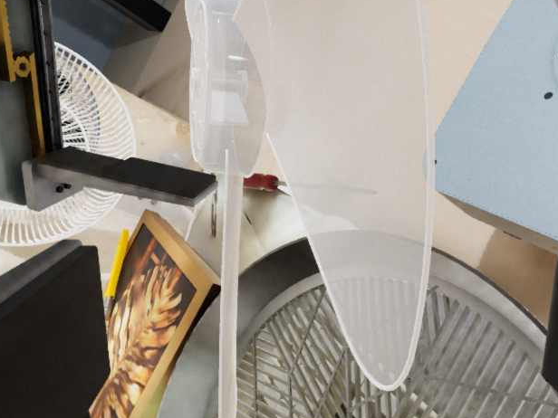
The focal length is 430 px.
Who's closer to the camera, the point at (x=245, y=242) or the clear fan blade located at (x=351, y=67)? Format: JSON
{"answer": "clear fan blade located at (x=351, y=67)"}
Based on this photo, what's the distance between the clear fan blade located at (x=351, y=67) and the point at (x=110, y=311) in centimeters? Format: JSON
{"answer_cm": 55.0}
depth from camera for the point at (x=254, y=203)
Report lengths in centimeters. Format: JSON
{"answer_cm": 57.1}
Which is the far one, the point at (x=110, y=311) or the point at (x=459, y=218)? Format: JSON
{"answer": "point at (x=459, y=218)"}
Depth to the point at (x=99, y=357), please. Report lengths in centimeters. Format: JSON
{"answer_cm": 8.3}
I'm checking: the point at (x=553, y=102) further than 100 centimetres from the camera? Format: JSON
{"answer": false}
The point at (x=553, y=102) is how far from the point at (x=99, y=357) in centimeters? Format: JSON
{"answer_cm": 77.1}
